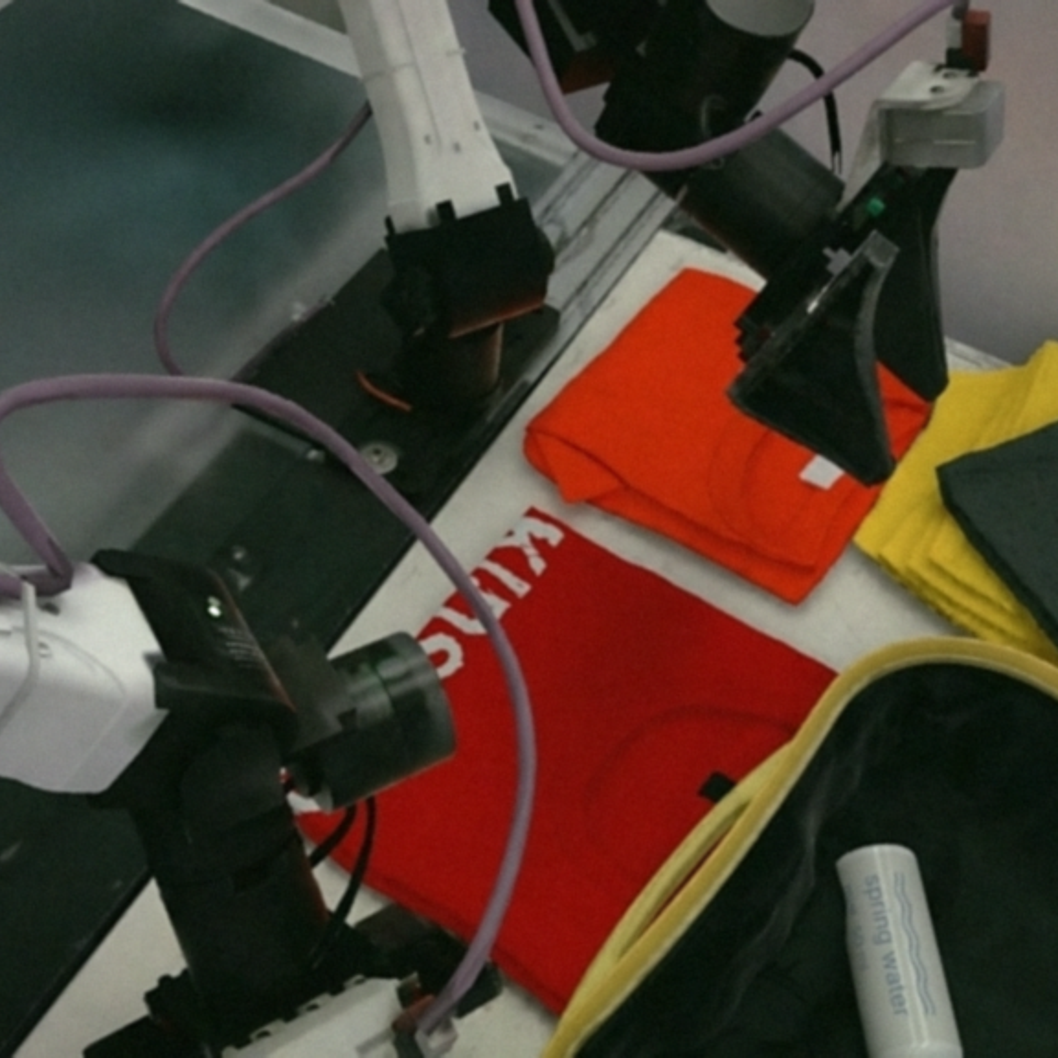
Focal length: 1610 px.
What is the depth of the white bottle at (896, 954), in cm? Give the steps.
True size: about 4.3 cm
Edges: (850, 964), (936, 947)
Size in pixels = sqrt((936 - 850)^2 + (964 - 947)^2) = 88 px
Depth = focal length * true size / size in pixels = 1610 * 4.3 / 88 = 78.7 cm
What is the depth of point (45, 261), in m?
1.074
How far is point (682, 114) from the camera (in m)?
0.707
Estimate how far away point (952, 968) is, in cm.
81.6
